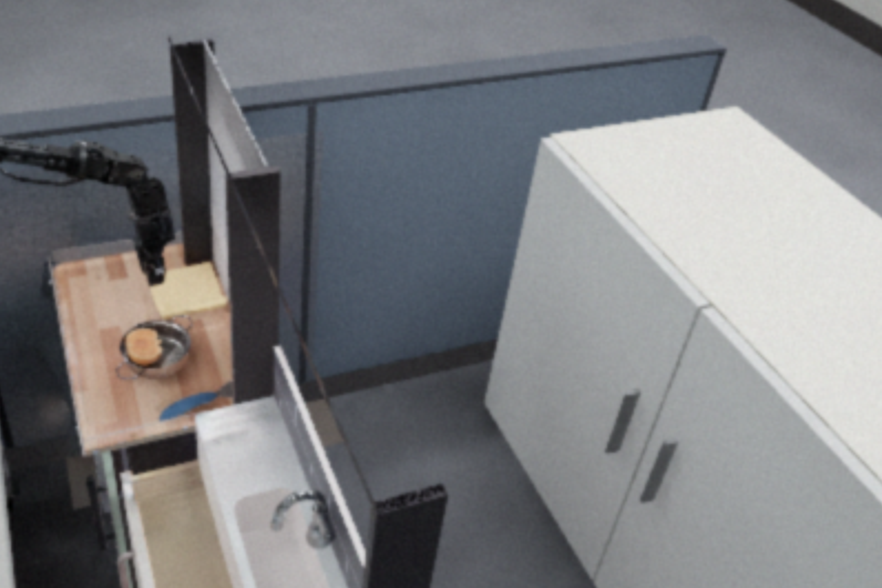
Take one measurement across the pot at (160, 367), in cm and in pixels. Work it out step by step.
Actual span ≈ 10.0 cm
Edge pixels: (120, 347), (190, 347)
Span in pixels = 190 − 120 = 70 px
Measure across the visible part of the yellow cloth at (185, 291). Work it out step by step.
Actual span ≈ 10.5 cm
Edge pixels: (153, 298), (219, 284)
Span in pixels = √((219 − 153)² + (298 − 284)²) = 67 px
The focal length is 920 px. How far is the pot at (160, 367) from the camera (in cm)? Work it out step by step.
Depth = focal length × actual span ÷ span in pixels = 920 × 10.0 ÷ 70 = 131.4 cm
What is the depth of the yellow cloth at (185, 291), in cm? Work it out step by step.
Depth = focal length × actual span ÷ span in pixels = 920 × 10.5 ÷ 67 = 144.2 cm
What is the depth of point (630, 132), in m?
1.59
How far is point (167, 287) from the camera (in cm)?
145.3
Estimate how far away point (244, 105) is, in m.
1.49
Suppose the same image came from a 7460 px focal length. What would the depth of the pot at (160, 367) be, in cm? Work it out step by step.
Depth = focal length × actual span ÷ span in pixels = 7460 × 10.0 ÷ 70 = 1065.7 cm
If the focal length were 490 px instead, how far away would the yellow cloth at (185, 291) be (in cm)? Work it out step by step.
Depth = focal length × actual span ÷ span in pixels = 490 × 10.5 ÷ 67 = 76.8 cm
